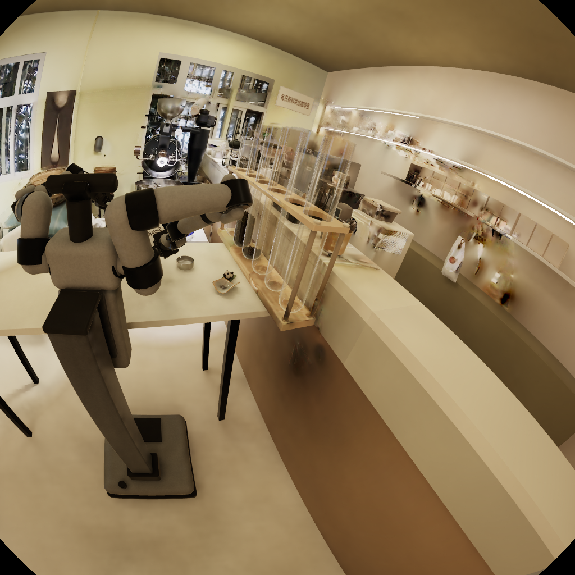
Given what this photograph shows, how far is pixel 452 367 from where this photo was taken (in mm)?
596

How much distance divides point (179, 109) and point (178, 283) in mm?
1771

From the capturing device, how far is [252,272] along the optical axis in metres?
1.163

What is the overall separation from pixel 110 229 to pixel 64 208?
241.3cm

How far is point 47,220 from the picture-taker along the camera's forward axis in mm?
419

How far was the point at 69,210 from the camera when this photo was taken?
0.400 metres

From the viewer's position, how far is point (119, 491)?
80.5 centimetres

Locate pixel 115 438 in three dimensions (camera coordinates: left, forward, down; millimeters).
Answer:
(573, 642, 504)

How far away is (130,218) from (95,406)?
0.516 m

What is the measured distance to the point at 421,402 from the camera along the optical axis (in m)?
0.576

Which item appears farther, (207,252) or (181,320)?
(207,252)

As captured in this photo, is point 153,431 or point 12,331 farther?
point 153,431

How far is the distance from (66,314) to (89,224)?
0.199 metres

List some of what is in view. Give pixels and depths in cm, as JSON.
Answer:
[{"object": "coffee roaster machine", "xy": [159, 149], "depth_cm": 197.2}, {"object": "wooden rack", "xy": [303, 182], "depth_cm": 82.7}]

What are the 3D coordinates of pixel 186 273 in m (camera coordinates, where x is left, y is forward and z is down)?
(0.437, 1.083, -0.062)

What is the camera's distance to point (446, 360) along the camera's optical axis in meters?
0.618

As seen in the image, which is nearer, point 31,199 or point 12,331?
point 31,199

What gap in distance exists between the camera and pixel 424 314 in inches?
31.78
